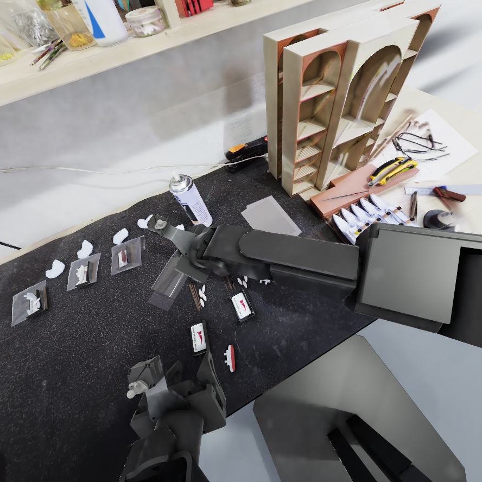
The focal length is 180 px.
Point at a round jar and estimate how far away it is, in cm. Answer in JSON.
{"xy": [153, 16], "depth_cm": 25.5}
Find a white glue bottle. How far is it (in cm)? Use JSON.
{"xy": [99, 5], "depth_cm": 23.6}
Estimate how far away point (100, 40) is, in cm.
26.1
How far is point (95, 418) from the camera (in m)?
0.336
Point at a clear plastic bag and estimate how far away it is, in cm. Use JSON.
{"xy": [87, 265], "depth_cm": 47.6}
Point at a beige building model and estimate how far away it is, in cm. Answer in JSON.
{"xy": [328, 87], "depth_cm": 33.4}
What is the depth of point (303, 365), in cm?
33.7
